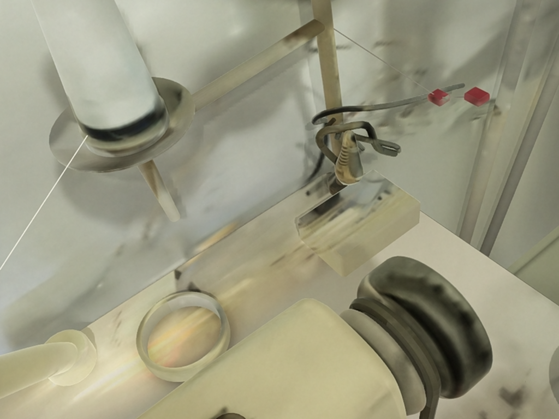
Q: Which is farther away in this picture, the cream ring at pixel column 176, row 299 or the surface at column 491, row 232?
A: surface at column 491, row 232
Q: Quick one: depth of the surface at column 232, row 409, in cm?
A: 29.3
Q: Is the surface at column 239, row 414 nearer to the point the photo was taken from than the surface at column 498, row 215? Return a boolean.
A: True
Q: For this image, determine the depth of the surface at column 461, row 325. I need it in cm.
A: 32.7
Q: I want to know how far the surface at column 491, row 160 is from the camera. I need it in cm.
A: 95.0
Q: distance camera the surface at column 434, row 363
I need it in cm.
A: 33.7
